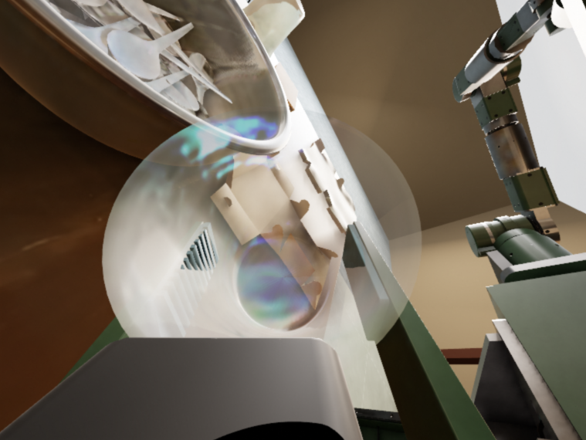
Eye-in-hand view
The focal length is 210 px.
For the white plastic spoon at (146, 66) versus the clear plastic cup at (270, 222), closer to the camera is the clear plastic cup.
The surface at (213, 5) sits 28.1 centimetres from the camera.
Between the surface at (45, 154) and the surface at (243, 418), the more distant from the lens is the surface at (45, 154).
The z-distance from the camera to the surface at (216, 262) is 11.2 centimetres.
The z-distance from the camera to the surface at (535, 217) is 46.7 centimetres.
